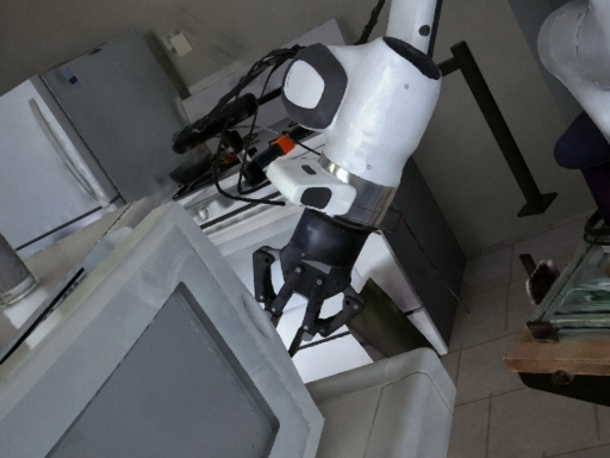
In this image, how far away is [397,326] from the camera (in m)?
2.50

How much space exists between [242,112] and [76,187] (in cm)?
151.6

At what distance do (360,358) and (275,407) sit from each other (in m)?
2.03

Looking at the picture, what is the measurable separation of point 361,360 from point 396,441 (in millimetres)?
2018

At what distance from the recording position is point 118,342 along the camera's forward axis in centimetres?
58.2

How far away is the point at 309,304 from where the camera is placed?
81.8 centimetres

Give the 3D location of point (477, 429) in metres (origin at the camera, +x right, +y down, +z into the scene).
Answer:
(0.499, 0.581, 2.192)

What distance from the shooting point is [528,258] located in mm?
1256

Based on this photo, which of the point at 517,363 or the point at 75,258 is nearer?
the point at 75,258

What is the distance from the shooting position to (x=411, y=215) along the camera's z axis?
2.79m

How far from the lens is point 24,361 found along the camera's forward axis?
0.51 m

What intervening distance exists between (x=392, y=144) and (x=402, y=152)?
0.052 feet

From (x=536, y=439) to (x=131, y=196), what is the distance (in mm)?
1593

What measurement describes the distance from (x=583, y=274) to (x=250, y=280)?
1677 millimetres

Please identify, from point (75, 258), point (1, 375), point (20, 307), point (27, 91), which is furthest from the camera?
point (27, 91)

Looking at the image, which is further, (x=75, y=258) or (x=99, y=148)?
(x=99, y=148)

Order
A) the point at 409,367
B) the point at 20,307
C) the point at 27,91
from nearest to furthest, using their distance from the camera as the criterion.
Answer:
the point at 20,307, the point at 409,367, the point at 27,91

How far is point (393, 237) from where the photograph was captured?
8.411 ft

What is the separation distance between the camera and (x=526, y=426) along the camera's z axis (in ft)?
6.87

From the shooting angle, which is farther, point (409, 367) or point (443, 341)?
point (443, 341)

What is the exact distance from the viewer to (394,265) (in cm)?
251.4

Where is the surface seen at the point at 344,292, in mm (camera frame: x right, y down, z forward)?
(43, 69, 818)

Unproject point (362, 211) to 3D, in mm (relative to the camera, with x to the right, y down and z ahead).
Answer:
(58, -17, 761)
